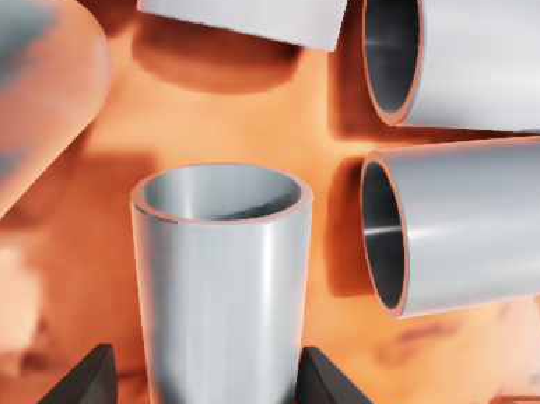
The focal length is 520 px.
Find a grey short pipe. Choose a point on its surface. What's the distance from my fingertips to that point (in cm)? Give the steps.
Where the fingertips would meet: at (207, 367), depth ≈ 10.9 cm
Grey short pipe: at (246, 252), depth ≈ 7.5 cm
Forward = object depth - fingertip depth = 7.5 - 10.9 = -3.4 cm
Right of the fingertips ≈ 0.5 cm
Down from the fingertips ≈ -2.4 cm
Total distance = √(forward² + right² + down²) = √((-3.4)² + 0.5² + (-2.4)²) = 4.2 cm
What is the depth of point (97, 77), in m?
0.079
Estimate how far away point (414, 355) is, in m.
0.121
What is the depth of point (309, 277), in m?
0.111
